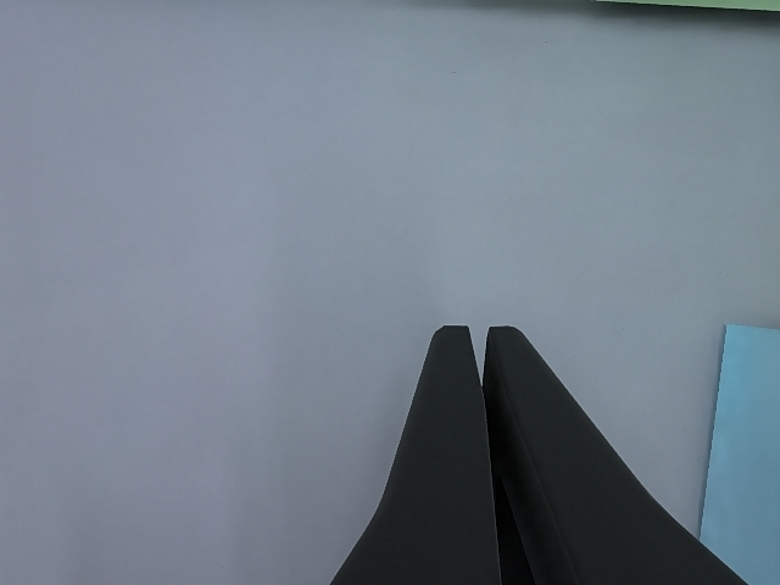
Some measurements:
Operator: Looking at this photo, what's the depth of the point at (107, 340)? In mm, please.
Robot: Estimated at 164 mm.
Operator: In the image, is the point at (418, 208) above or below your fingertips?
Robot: The point at (418, 208) appears above the fingertips in the image.
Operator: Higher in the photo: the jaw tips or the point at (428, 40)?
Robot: The point at (428, 40) is higher in the photo.
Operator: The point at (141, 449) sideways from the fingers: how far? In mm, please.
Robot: My estimate is 54 mm to the left.
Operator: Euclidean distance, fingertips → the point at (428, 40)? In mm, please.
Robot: 84 mm in a straight line.
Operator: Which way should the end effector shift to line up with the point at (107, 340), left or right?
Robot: That's left.
